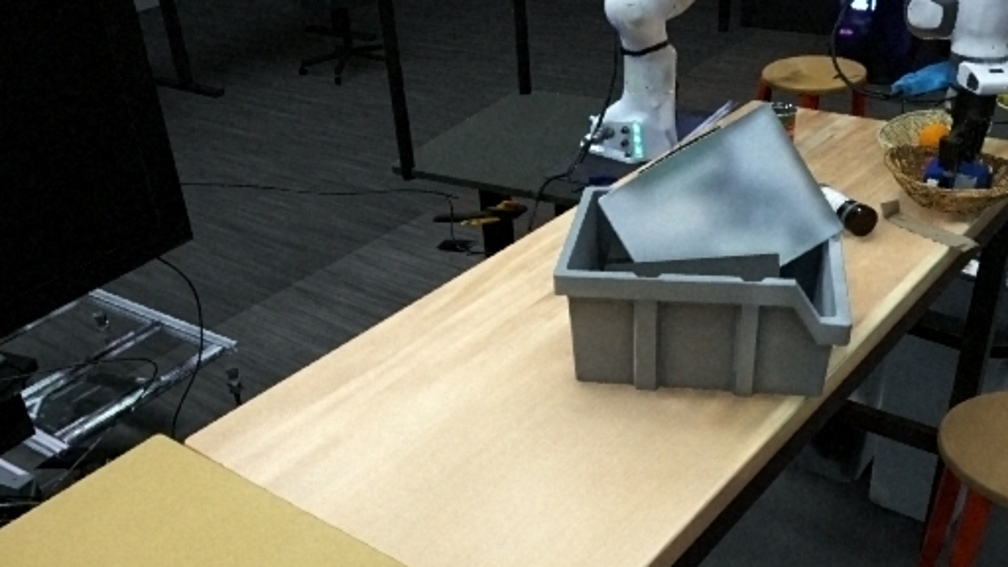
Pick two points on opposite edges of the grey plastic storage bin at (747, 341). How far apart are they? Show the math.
Actual size ~ 35.2 cm
Opposite edges: (553, 278), (852, 320)
Size in pixels = sqrt((852 - 553)**2 + (320 - 278)**2) = 302 px
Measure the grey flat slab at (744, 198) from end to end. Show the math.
Actual size ~ 25.6 cm
Opposite edges: (639, 261), (805, 162)
Size in pixels = sqrt((805 - 639)**2 + (261 - 162)**2) = 193 px
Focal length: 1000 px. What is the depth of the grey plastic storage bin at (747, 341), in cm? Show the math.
Distance = focal length * actual size / size in pixels = 1000 * 35.2 / 302 = 116.6 cm
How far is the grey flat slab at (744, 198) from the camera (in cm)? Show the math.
Distance = focal length * actual size / size in pixels = 1000 * 25.6 / 193 = 132.6 cm
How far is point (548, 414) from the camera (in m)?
1.258
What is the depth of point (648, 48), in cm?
208.4
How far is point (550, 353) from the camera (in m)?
1.380
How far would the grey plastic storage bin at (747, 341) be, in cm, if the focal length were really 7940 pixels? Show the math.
Distance = focal length * actual size / size in pixels = 7940 * 35.2 / 302 = 925.5 cm
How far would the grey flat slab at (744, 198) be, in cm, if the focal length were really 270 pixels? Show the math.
Distance = focal length * actual size / size in pixels = 270 * 25.6 / 193 = 35.8 cm
